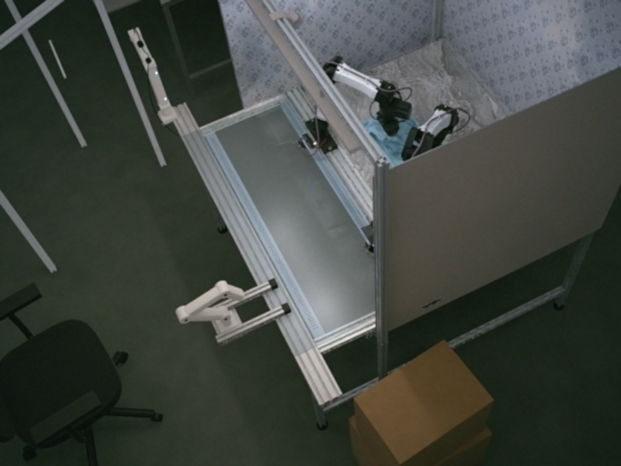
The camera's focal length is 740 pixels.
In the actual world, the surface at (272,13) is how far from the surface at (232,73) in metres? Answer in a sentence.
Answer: In the real scene, the surface at (272,13) and the surface at (232,73) are separated by 2.45 meters, point to point.
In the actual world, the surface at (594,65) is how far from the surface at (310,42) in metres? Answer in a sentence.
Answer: In the real scene, the surface at (594,65) and the surface at (310,42) are separated by 1.22 meters, point to point.
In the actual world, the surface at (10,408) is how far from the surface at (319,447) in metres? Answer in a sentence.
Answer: In the real scene, the surface at (10,408) and the surface at (319,447) are separated by 1.31 meters, point to point.
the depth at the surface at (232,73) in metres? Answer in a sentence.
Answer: The surface at (232,73) sits 4.64 meters from the camera.
